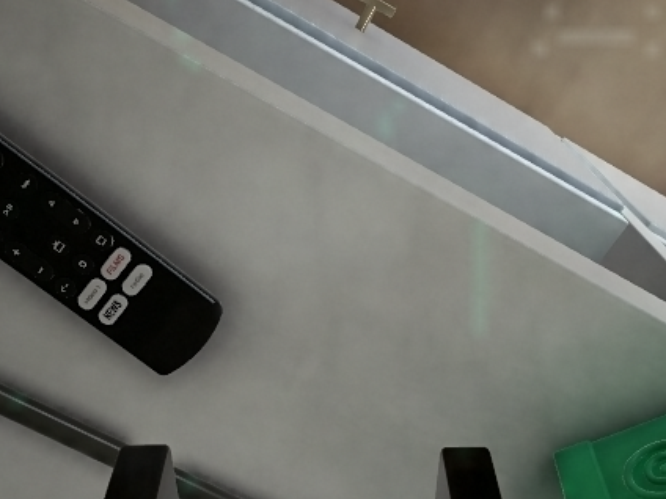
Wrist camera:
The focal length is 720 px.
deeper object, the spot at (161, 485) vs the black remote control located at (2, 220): black remote control located at (2, 220)
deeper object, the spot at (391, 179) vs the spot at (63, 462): spot at (63, 462)
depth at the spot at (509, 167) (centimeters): 45.2
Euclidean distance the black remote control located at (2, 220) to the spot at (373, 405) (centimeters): 15.3
